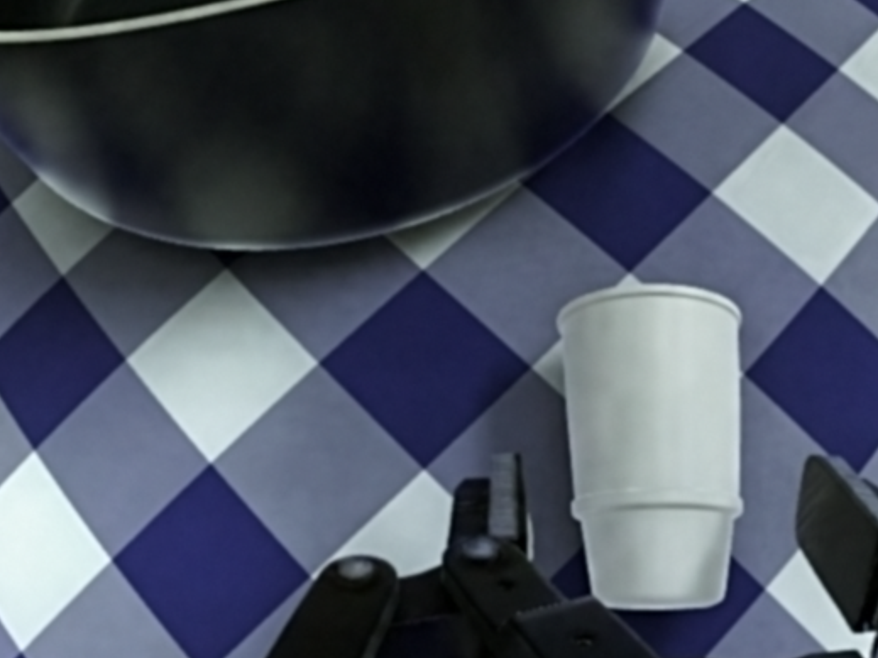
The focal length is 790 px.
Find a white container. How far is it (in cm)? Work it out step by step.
Position in the image: (665, 432)
Opposite edges: (648, 284), (651, 608)
Apparent size = sqrt((651 - 648)^2 + (608 - 284)^2) = 324 px
True size ≈ 7.1 cm
Distance = focal length * true size / apparent size = 790 * 7.1 / 324 = 17.3 cm
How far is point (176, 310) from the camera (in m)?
0.221
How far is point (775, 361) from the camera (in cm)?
21.1
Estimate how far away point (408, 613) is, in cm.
11.1
